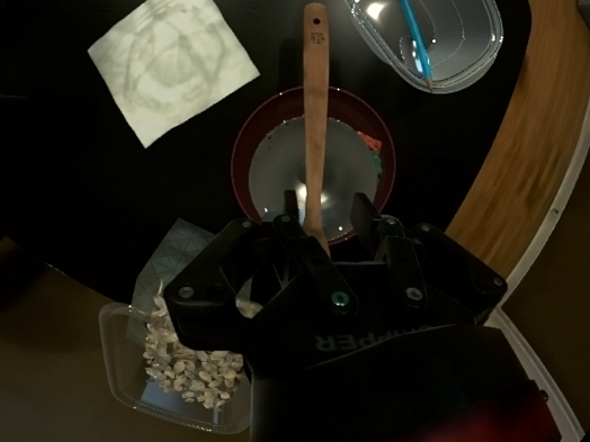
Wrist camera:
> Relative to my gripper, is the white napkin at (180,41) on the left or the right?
Left
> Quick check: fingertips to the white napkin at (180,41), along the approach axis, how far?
About 5.7 in
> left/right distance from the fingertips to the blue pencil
3.9 in to the right
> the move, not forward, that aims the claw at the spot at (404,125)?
4.9 in to the right and 1.5 in up
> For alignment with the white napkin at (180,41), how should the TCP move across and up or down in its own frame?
5.4 in to the left and 5.2 in up
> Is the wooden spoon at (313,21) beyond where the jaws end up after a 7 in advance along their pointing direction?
No
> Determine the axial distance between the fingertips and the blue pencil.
About 2.5 in
